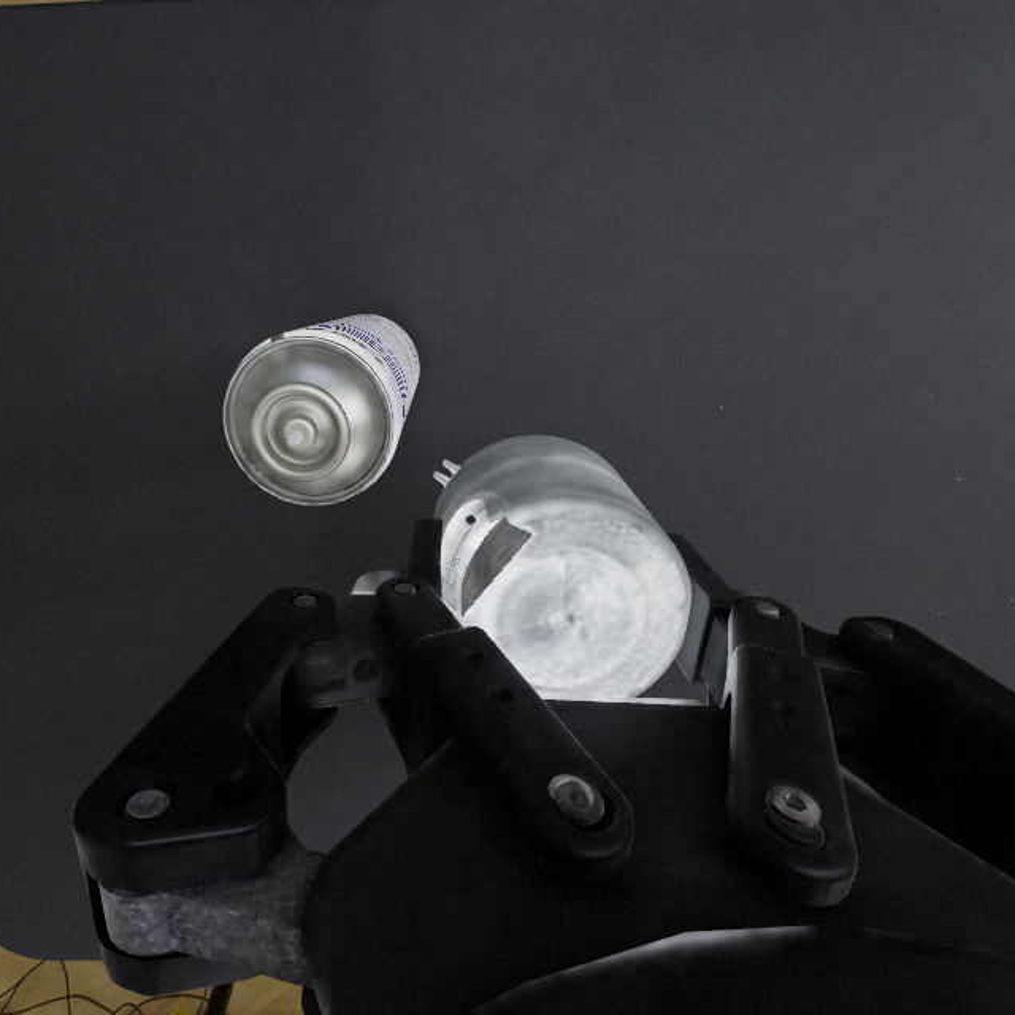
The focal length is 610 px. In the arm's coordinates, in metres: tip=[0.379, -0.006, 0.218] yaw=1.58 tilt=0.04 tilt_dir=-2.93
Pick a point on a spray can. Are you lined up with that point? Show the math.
Spray can: pixel (357, 389)
Going straight down, the gripper lands at: (490, 410)
Error right in the picture ≈ -0.056 m
Error up in the picture ≈ 0.036 m
Picture right, in the arm's axes = (cos(yaw), sin(yaw)) = (cos(1.58), sin(1.58)) = (-0.009, 1.000)
Picture up, in the arm's axes = (-sin(yaw), cos(yaw)) = (-1.000, -0.009)
Move = error right · picture right + error up · picture up = -0.056 · (-0.009, 1.000) + 0.036 · (-1.000, -0.009) = (-0.035, -0.056) m
Target = tip + move = (0.379, -0.006) + (-0.035, -0.056) = (0.344, -0.062) m
Distance to move = √((-0.035)² + (-0.056)²) = 0.066 m
Lined up (within 0.02 m)? 0.066 ≥ 0.02, so no
